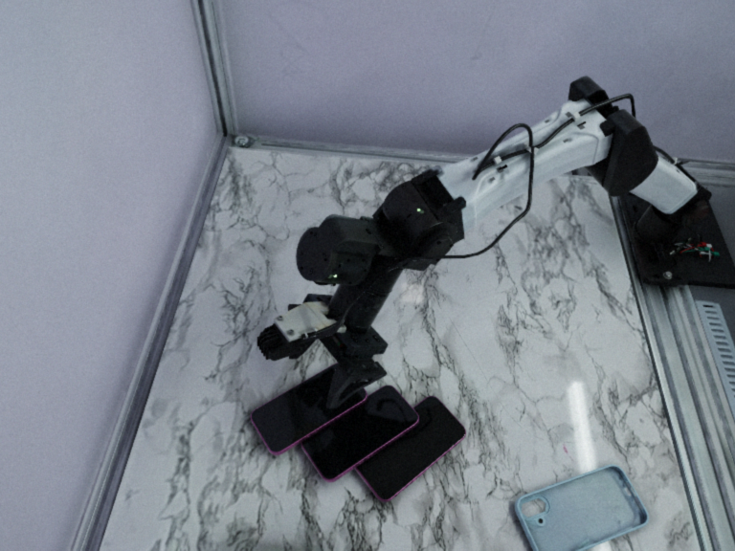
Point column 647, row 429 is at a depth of 74 cm.
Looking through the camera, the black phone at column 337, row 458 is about 67 cm away.
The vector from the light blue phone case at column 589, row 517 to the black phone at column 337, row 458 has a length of 31 cm.
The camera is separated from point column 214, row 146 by 103 cm.
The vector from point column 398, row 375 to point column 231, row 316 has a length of 26 cm.
